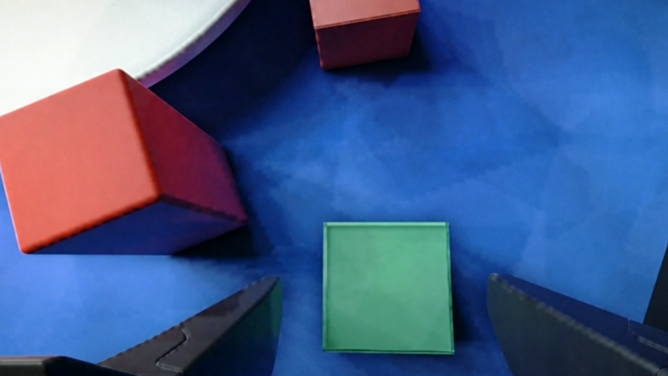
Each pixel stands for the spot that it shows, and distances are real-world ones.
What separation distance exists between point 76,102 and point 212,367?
0.188 ft

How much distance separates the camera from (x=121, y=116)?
0.080 metres

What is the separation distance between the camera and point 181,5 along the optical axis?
14.7 cm

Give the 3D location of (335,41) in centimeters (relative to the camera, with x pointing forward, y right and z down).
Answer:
(12.6, 0.1, -4.4)

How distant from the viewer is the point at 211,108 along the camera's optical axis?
0.143m

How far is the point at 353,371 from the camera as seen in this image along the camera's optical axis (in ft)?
0.411

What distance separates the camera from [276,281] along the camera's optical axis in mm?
101

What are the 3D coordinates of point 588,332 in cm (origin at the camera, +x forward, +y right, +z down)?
(6.7, 4.1, 2.3)

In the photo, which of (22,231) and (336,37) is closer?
(22,231)

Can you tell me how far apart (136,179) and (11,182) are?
0.025 metres

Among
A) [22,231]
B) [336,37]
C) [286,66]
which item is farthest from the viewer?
[286,66]

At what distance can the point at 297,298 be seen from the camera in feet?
0.426

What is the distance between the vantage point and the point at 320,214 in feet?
0.441

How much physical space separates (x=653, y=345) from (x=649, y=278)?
0.080 m

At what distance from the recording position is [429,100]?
0.457ft

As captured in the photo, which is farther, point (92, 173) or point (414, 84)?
point (414, 84)

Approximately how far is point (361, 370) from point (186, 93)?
10.8 centimetres
